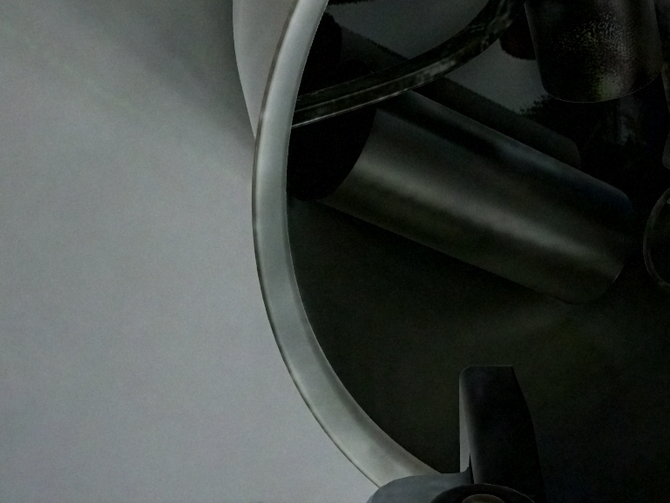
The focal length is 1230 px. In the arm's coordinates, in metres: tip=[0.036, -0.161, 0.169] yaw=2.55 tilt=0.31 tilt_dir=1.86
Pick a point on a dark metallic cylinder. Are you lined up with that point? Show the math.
Dark metallic cylinder: pixel (447, 171)
Spot straight below the gripper: (377, 102)
Offset right in the picture ≈ 0.015 m
Offset up in the picture ≈ -0.017 m
Picture right, in the arm's axes = (cos(yaw), sin(yaw)) = (cos(2.55), sin(2.55)) = (-0.830, 0.558)
Picture up, in the arm's axes = (-sin(yaw), cos(yaw)) = (-0.558, -0.830)
Move = offset right × picture right + offset up × picture up = 0.015 × (-0.830, 0.558) + (-0.017) × (-0.558, -0.830) = (-0.003, 0.022) m
Target = tip + move = (0.036, -0.161) + (-0.003, 0.022) = (0.033, -0.139) m
Length of the move = √((-0.003)² + 0.022²) = 0.022 m
Lined up (within 0.02 m)? 0.022 ≥ 0.02, so no
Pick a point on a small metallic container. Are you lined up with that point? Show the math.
Small metallic container: pixel (599, 44)
Spot straight below the gripper: (377, 102)
Offset right in the picture ≈ 0.052 m
Offset up in the picture ≈ 0.010 m
Picture right, in the arm's axes = (cos(yaw), sin(yaw)) = (cos(2.55), sin(2.55)) = (-0.830, 0.558)
Picture up, in the arm's axes = (-sin(yaw), cos(yaw)) = (-0.558, -0.830)
Move = offset right × picture right + offset up × picture up = 0.052 × (-0.830, 0.558) + 0.010 × (-0.558, -0.830) = (-0.049, 0.021) m
Target = tip + move = (0.036, -0.161) + (-0.049, 0.021) = (-0.013, -0.140) m
Length of the move = √((-0.049)² + 0.021²) = 0.053 m
Lined up (within 0.02 m)? 0.053 ≥ 0.02, so no
